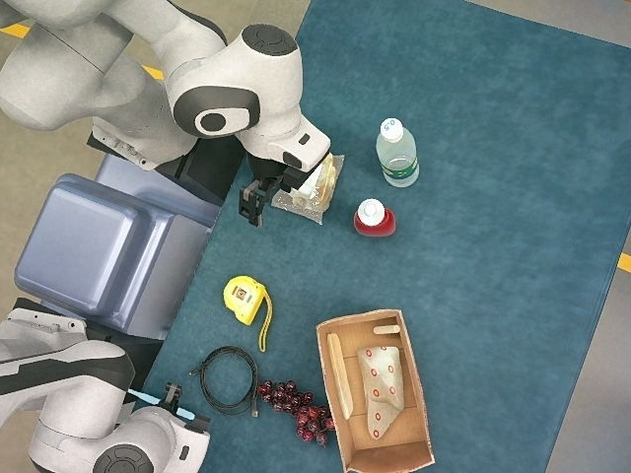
Tell me: the surface at (137, 451) or the yellow tape measure at (248, 300), which is nearer the camera?
surface at (137, 451)
Quick check: how far is the grapes at (275, 397) from the yellow tape measure at (248, 300)? Report lengths in m. Leave out the unit.
0.179
Give me the range from the camera to the cable at (242, 353). Report lengths in m. Leave out the unit.
1.073
Measure the cable at (242, 353) to the surface at (137, 451), straight line. Report lengths in m. Leave out the unit.
0.362
camera to the clear water bottle at (399, 175) distance pls
Report lengths in m. Leave out the unit.
1.003
